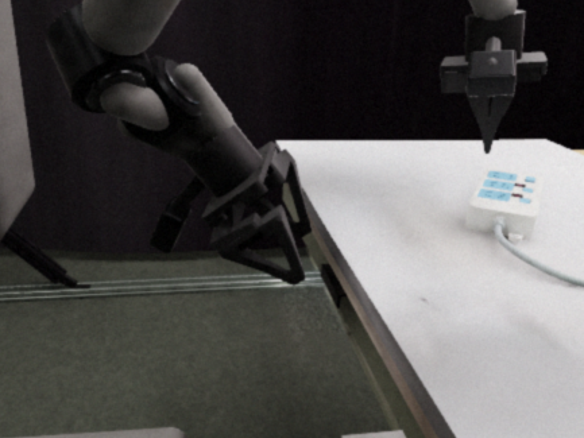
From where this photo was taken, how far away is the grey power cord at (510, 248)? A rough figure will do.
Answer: approx. 2 feet
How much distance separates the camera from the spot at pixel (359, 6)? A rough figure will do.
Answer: approx. 6 feet
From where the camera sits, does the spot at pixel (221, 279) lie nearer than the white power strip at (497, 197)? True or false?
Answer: false
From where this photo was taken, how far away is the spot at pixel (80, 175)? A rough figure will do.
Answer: approx. 6 feet
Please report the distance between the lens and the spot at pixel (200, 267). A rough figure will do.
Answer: approx. 6 feet
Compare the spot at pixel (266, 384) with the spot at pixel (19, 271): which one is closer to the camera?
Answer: the spot at pixel (266, 384)
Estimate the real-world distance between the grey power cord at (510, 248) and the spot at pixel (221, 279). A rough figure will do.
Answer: approx. 4 feet
